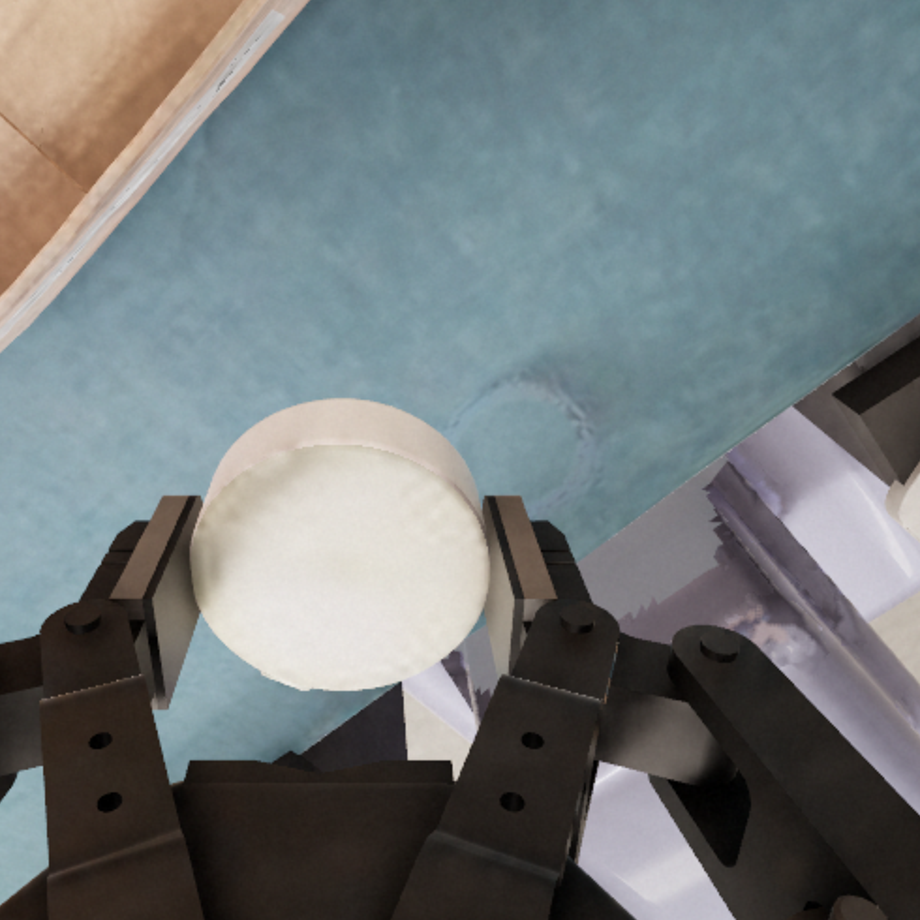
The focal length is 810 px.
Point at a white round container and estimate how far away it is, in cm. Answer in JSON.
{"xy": [361, 521], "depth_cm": 14.3}
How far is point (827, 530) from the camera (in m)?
0.82
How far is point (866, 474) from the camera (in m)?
0.78
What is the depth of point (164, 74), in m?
0.29
